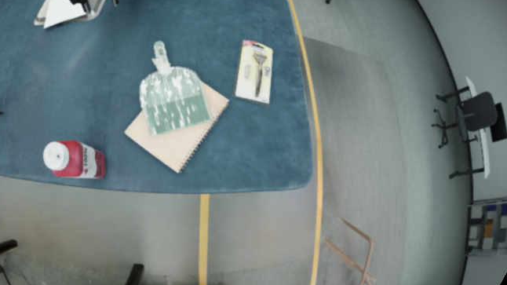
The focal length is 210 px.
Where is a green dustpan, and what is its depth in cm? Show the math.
Location: (176, 104)
Edge pixels: (139, 93), (199, 77)
Apparent size = √((199 - 139)² + (93 - 77)²) = 62 px
Real size ≈ 13.7 cm
Depth = focal length × real size / apparent size = 210 × 13.7 / 62 = 46.4 cm
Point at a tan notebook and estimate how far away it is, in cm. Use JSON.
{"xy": [162, 147], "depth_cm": 44.4}
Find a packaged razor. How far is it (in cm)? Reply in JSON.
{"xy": [252, 75], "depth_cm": 55.7}
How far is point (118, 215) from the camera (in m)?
1.01
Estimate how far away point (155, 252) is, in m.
1.02
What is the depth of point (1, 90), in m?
0.35
